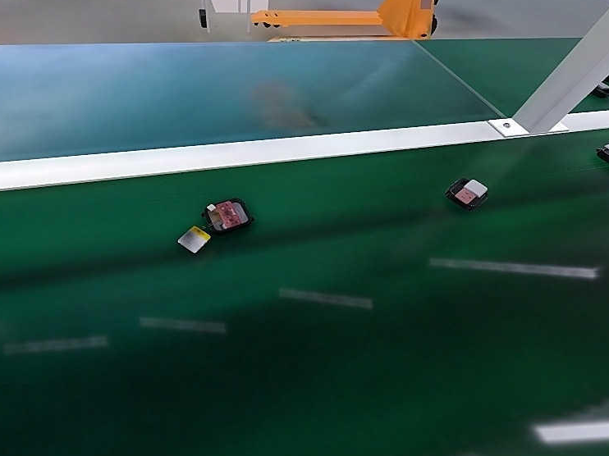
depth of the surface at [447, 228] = 33.0 centimetres
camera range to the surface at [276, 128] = 38.0 centimetres
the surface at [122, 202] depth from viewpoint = 26.0 centimetres
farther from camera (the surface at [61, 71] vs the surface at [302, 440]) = The surface at [61, 71]
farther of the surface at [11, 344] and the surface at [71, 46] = The surface at [71, 46]
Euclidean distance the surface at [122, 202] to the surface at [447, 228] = 35.0 centimetres
